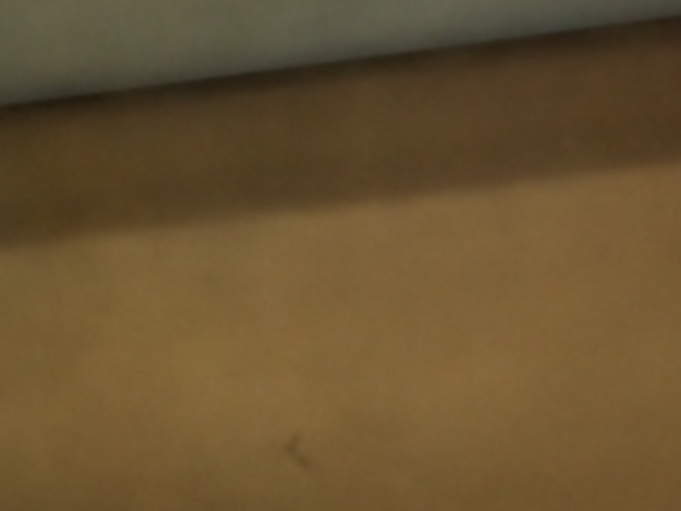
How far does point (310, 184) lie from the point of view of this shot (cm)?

10.6 cm

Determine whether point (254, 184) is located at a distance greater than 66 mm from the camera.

Yes

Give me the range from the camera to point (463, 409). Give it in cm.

11.2 cm

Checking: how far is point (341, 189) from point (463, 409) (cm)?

3.4 cm

